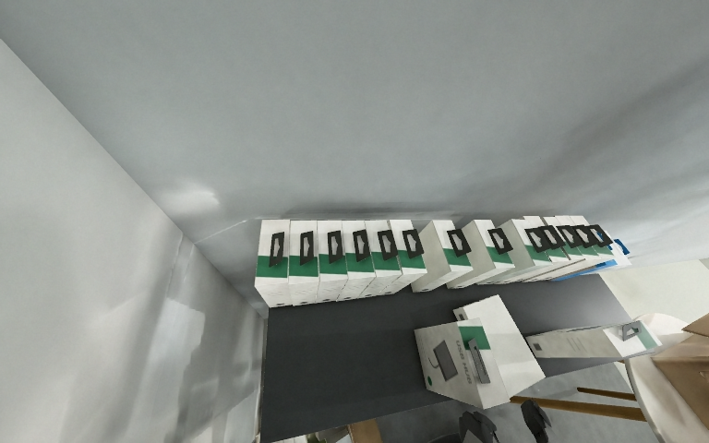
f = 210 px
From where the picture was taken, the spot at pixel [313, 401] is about 14.1 in away.
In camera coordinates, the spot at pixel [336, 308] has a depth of 17.4 in.
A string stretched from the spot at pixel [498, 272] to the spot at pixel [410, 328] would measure 8.1 in.
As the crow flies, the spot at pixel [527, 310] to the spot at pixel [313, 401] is 20.7 in.
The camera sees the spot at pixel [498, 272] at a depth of 16.2 in.
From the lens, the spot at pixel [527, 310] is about 20.5 in away.
